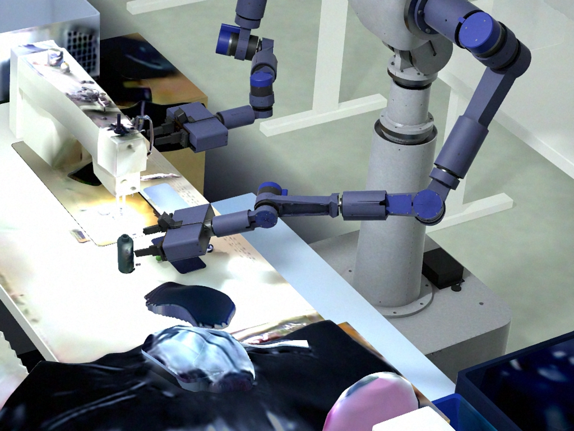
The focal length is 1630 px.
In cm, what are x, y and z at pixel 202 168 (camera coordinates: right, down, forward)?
(-24.6, -13.7, 470.8)

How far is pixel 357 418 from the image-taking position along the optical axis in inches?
114.46

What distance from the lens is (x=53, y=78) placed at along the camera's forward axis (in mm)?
3833

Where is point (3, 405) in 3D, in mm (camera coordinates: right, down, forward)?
(-570, 381, 3270)

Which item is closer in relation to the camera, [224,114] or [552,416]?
[552,416]

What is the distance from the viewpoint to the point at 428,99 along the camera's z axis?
13.131ft

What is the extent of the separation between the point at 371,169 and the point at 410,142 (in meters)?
0.14

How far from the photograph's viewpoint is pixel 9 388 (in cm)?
331.9

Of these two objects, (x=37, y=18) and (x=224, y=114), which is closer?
(x=224, y=114)

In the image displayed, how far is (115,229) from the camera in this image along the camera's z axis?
375.0 centimetres

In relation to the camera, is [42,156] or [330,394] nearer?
[330,394]

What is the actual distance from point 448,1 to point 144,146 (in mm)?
748

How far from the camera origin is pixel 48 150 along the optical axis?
3944 mm

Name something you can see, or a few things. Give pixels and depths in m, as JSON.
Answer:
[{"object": "sewing machine", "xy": [49, 115], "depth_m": 3.886}, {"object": "dark teal cylinder", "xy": [125, 253], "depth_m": 3.579}, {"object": "white strip", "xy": [300, 344], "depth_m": 3.391}]

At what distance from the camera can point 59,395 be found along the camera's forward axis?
3.20 meters

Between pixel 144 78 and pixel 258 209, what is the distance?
4.132 ft

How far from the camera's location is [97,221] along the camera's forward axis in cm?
377.2

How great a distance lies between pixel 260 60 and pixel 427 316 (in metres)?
0.81
